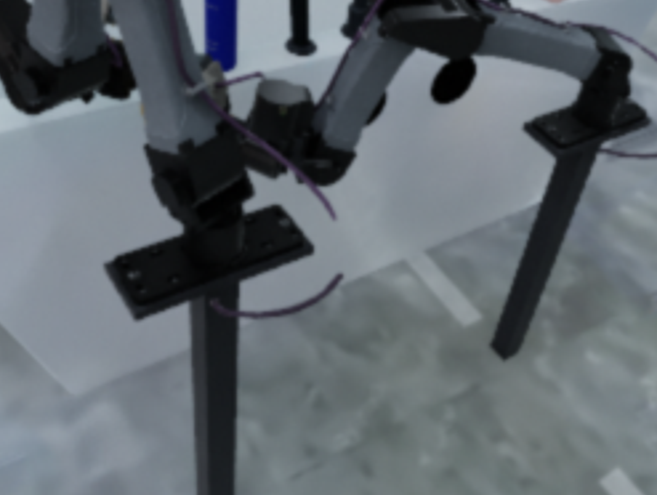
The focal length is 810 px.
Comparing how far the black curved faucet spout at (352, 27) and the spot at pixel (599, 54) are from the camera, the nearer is the spot at pixel (599, 54).
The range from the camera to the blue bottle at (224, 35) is 3.8 feet.
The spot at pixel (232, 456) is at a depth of 4.0 feet.
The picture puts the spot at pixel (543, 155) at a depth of 5.9 feet.
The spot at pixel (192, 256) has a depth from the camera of 3.0 feet.
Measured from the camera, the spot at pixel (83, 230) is 4.0 feet away.
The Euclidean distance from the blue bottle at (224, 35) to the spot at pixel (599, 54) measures 1.7 feet.
